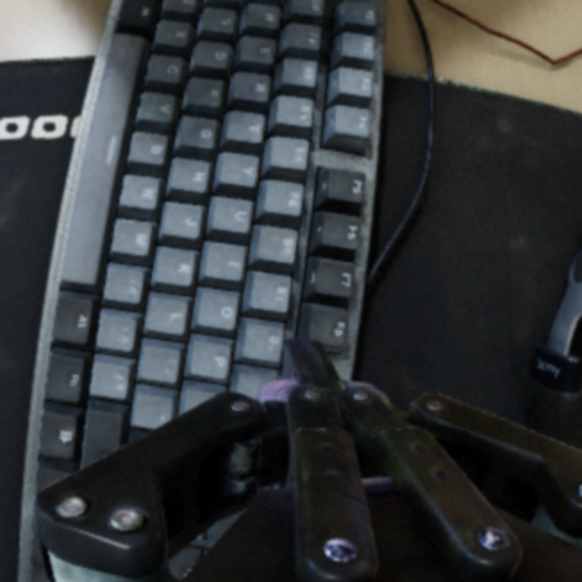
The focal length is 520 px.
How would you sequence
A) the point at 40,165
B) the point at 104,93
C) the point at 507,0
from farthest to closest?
the point at 507,0 → the point at 40,165 → the point at 104,93

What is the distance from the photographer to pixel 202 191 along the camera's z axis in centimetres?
20.2

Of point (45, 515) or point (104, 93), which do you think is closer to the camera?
point (45, 515)

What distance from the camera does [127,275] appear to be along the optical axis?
196 mm

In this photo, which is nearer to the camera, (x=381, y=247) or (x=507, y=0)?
(x=381, y=247)

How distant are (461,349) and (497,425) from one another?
13.8 centimetres

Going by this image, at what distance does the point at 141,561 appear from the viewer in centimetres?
7.2

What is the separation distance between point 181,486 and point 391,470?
4.2 centimetres

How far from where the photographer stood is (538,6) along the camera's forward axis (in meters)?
0.28

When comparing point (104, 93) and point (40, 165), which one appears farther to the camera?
point (40, 165)

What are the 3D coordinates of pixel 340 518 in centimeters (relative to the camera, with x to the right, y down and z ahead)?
(0.8, 3.5, 7.6)

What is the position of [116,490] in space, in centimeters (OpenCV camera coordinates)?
(-3.0, 3.4, 8.2)

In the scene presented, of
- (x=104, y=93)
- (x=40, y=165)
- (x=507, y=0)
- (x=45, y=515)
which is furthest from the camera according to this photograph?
(x=507, y=0)

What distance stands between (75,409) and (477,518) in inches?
6.64

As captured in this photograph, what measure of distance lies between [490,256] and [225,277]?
14.1cm

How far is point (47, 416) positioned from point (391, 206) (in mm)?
183

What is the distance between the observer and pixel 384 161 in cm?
24.9

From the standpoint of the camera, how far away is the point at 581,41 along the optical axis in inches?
11.29

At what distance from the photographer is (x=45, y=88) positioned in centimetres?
22.3

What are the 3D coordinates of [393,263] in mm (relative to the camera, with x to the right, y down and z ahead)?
(49, -13, 246)

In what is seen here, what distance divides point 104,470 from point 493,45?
302 millimetres

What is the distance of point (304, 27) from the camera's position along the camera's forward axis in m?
0.21

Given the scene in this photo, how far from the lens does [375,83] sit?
224 mm
